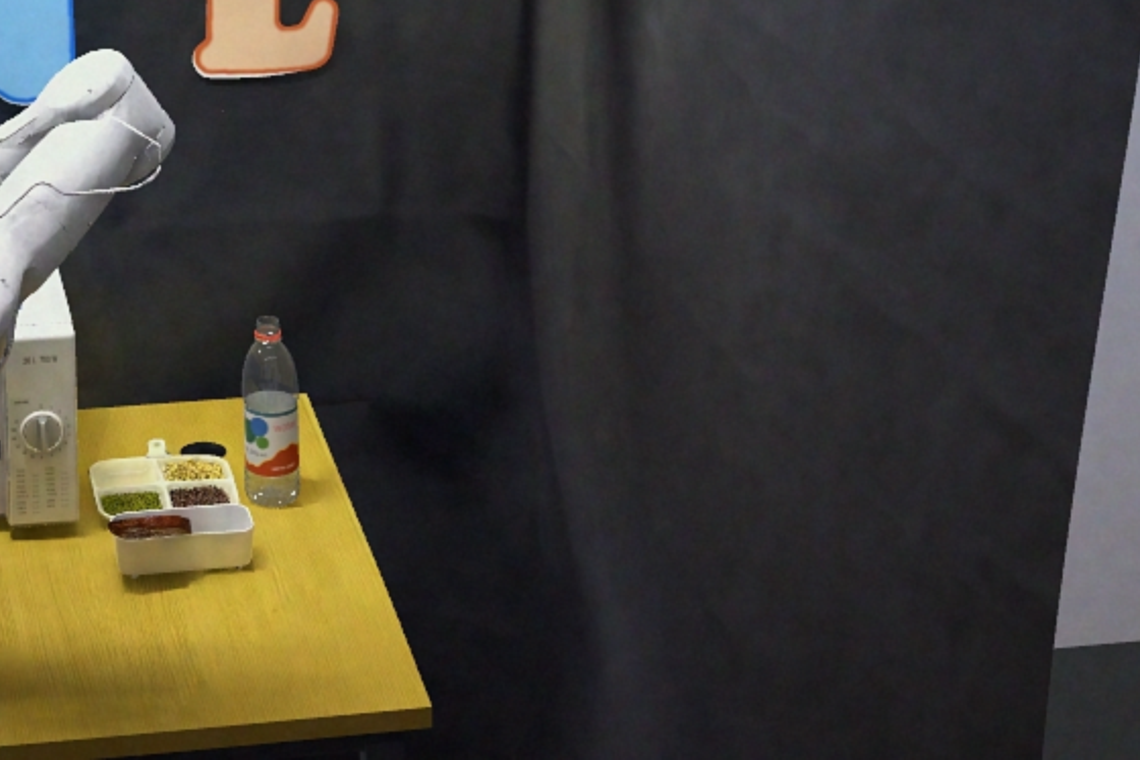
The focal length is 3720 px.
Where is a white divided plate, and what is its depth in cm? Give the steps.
Location: (115, 477)
Opposite edges: (91, 487), (229, 467)
Apparent span = √((229 - 91)² + (487 - 467)²) = 139 px
Physical span ≈ 16.4 cm
Depth = focal length · physical span / apparent span = 3720 · 16.4 / 139 = 438.9 cm
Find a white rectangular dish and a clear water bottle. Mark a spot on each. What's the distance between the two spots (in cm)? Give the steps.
White rectangular dish: at (212, 524), depth ≈ 420.1 cm
Clear water bottle: at (269, 422), depth ≈ 425.8 cm
Gap across the image ≈ 12.7 cm
Depth gap = 425.8 - 420.1 = 5.7 cm
Straight-line distance = √(gap across the image² + depth gap²) = √(12.7² + 5.7²) = 13.9 cm
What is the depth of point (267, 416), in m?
4.255
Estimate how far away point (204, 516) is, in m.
4.194
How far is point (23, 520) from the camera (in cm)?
419.7
